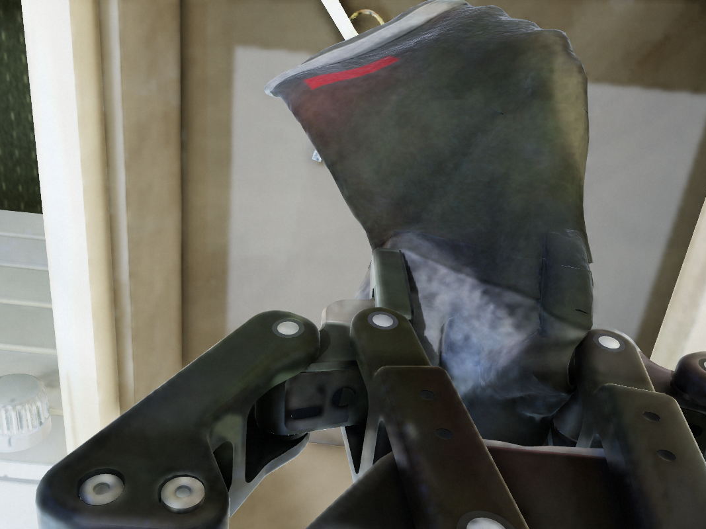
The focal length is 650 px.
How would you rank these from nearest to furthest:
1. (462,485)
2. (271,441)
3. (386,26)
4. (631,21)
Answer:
(462,485) < (271,441) < (386,26) < (631,21)

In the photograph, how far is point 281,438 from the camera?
0.410 ft

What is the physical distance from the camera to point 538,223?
14.0 centimetres

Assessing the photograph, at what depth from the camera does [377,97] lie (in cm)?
17.4

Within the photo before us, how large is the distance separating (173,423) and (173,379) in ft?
0.036

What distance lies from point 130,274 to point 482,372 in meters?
0.210

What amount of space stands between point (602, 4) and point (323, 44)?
143mm

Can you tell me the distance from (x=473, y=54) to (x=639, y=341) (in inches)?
11.76

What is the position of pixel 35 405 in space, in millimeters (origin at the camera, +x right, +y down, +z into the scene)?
(-204, 90, 409)

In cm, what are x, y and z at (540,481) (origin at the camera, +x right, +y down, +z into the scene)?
(2.7, 3.1, 9.3)

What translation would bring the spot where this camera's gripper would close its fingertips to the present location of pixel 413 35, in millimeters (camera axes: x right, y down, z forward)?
(-8, -78, 29)

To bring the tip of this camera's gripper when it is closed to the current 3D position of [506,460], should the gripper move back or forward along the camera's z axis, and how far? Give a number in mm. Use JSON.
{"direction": "back", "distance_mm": 77}

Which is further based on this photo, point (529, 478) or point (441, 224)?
point (441, 224)

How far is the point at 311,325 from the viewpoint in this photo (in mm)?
122

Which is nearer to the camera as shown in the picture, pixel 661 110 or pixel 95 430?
pixel 95 430

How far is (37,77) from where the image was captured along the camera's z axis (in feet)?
0.795

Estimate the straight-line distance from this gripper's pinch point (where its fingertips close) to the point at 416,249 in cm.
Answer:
1.7

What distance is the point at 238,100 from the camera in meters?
0.354

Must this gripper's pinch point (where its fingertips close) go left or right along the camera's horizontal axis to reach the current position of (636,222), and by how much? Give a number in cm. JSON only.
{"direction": "right", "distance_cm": 13.7}

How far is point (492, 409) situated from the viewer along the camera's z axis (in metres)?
0.139

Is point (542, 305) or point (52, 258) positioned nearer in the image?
point (542, 305)

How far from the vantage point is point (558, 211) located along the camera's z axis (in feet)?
0.466

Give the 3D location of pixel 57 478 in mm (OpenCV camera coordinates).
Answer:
(-37, 27, 81)

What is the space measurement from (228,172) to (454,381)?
0.839 ft

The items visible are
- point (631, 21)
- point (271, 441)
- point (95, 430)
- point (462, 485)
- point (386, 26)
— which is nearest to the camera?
point (462, 485)

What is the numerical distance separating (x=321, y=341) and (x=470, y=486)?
53 mm

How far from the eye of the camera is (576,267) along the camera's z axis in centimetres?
12.9
